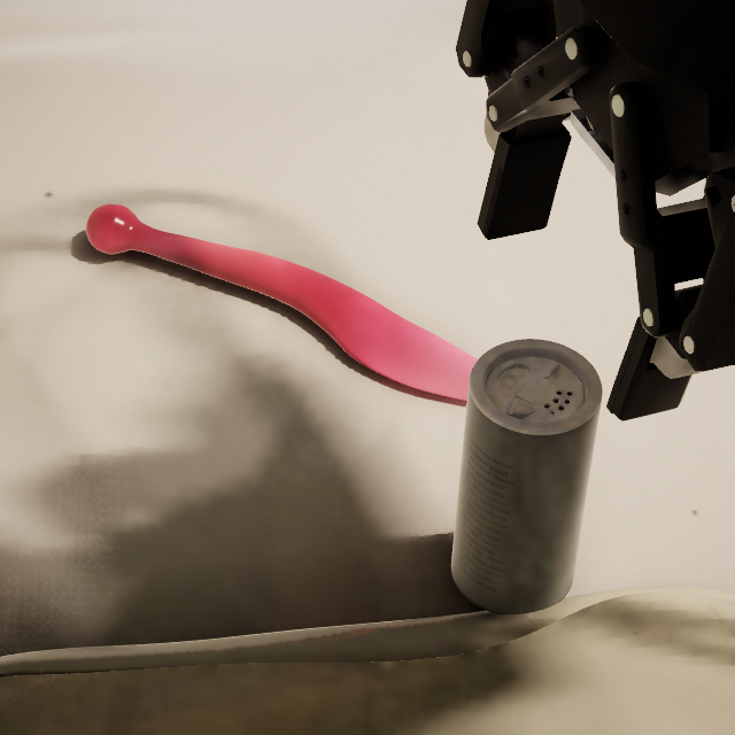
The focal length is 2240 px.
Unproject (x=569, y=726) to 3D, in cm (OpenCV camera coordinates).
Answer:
(6.2, 11.0, 69.1)

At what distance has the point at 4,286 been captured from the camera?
831 mm

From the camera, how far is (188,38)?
93.3 cm

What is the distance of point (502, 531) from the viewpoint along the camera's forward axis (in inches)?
27.78

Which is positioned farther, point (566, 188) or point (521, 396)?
point (566, 188)

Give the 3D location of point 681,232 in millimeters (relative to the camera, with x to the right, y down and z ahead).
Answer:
(83, -36, 593)

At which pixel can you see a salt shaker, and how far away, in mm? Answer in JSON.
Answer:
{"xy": [516, 401], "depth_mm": 685}

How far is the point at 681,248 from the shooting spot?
59.4 centimetres

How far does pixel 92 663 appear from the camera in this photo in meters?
0.705

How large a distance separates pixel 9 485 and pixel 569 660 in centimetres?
20.2

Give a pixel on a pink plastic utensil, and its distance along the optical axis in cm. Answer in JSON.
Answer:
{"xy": [381, 342], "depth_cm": 80.9}

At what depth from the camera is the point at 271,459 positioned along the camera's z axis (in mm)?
779

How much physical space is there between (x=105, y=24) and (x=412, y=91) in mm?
133

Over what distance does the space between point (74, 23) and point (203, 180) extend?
11.1cm

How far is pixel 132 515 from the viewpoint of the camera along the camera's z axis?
29.91 inches

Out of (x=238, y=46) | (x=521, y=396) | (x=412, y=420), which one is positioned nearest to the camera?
(x=521, y=396)

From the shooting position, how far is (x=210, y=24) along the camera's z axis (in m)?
0.940

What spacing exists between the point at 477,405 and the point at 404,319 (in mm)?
142

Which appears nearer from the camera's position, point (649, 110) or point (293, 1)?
point (649, 110)
